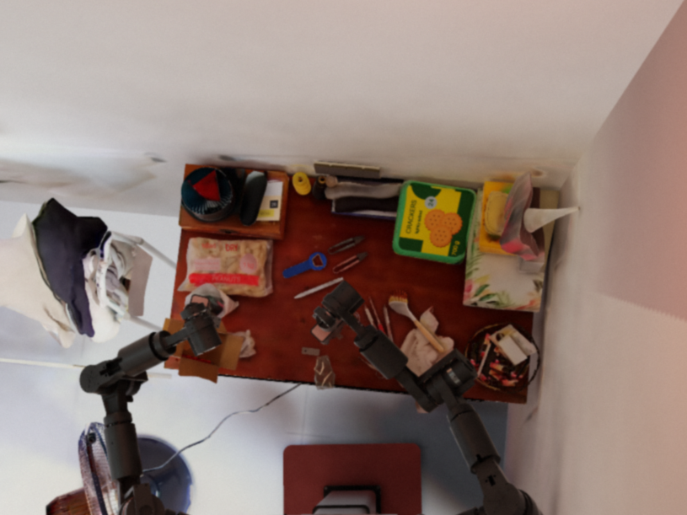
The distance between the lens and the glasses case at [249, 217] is 3.0 meters.
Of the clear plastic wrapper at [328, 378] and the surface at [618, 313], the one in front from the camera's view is the surface at [618, 313].
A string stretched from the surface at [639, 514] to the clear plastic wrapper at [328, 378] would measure 1.5 meters.
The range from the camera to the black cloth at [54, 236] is 3.1 meters.
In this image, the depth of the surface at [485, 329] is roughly 3.0 meters.
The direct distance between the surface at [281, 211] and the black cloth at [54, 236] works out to 0.6 meters.
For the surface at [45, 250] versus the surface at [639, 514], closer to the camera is the surface at [639, 514].
